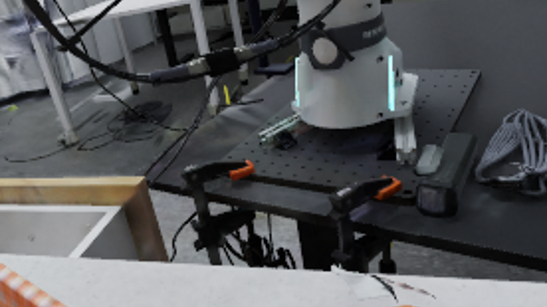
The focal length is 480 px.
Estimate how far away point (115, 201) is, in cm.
57.7
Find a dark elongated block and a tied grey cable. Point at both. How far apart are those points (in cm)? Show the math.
Dark elongated block: pixel (448, 169), depth ≈ 57.4 cm
Tied grey cable: pixel (504, 135), depth ≈ 67.0 cm
Offset across the image ≈ 12.7 cm
Depth offset = 67.0 − 57.4 = 9.6 cm
Distance = √(offset across the image² + depth offset²) = √(12.7² + 9.6²) = 15.9 cm
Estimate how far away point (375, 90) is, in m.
0.658
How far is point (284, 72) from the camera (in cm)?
109.9
